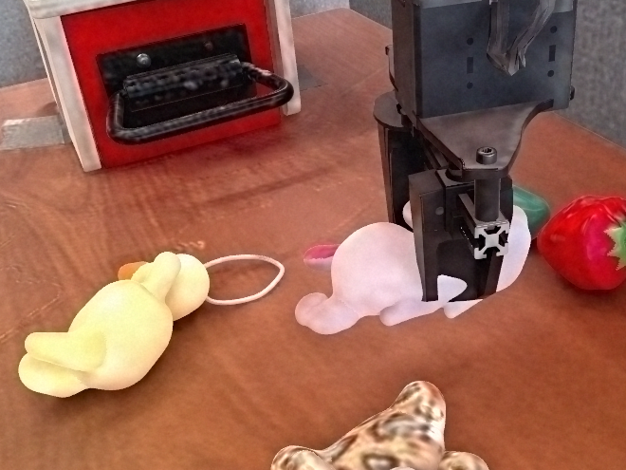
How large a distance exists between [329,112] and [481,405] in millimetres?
270

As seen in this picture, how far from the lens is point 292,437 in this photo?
0.29 m

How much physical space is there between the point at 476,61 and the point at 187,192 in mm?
245

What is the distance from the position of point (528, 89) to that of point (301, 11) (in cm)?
53.0

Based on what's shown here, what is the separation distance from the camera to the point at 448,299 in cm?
26.7

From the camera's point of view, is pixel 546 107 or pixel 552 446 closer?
pixel 546 107

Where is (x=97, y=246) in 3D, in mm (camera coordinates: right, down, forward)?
(-106, 6, 408)

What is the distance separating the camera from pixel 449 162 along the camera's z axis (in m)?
0.23

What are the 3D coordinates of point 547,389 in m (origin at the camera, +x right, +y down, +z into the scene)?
(0.085, 0.056, 0.291)

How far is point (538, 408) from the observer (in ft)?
0.93

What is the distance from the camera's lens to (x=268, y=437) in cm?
28.7

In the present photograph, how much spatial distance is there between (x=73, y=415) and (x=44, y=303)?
8.0 cm

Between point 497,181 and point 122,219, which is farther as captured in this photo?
point 122,219

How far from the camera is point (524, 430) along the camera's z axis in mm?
276

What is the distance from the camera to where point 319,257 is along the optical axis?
0.29 meters

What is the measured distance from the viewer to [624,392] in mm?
286

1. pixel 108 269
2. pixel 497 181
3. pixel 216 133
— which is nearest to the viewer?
pixel 497 181
